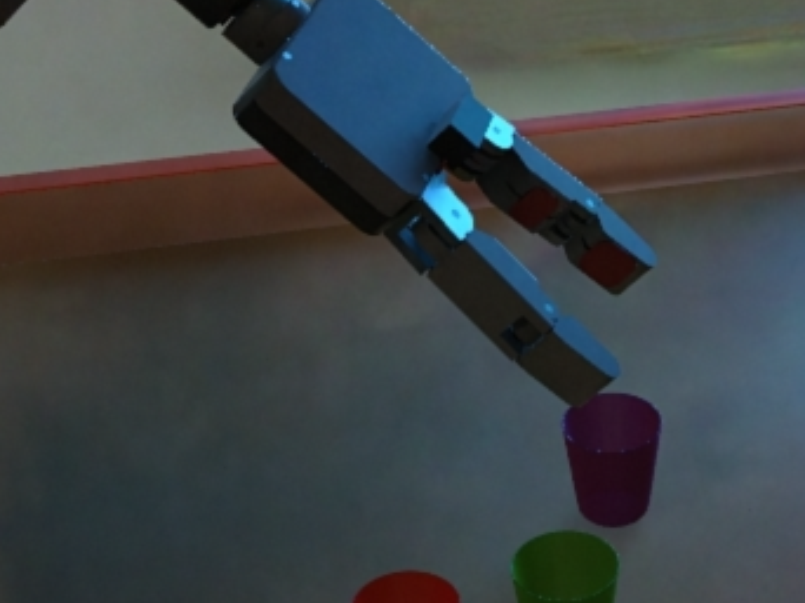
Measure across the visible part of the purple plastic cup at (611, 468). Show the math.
Actual size ≈ 10.4 cm
Endpoints: (611, 393), (611, 527)
Size in pixels = 527 − 393 = 134 px
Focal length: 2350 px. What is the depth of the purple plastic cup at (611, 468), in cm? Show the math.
Distance = focal length × actual size ÷ size in pixels = 2350 × 10.4 ÷ 134 = 182.4 cm
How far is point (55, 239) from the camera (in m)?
2.198
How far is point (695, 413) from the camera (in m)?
1.969
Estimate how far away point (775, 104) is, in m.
2.285
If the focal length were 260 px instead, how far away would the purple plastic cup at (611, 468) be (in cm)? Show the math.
Distance = focal length × actual size ÷ size in pixels = 260 × 10.4 ÷ 134 = 20.2 cm
